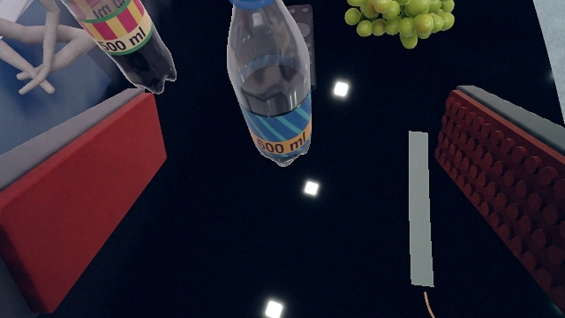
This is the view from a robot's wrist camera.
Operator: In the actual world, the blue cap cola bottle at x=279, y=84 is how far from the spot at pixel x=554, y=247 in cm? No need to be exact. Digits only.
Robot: 19
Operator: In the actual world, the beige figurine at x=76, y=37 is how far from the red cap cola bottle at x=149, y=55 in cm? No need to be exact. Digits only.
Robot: 16
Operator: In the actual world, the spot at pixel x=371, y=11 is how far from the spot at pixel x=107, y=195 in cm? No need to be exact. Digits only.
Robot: 40
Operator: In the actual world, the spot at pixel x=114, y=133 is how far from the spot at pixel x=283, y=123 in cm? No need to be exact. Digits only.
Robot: 20
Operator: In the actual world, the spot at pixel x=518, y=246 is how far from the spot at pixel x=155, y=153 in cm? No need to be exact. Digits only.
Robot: 9
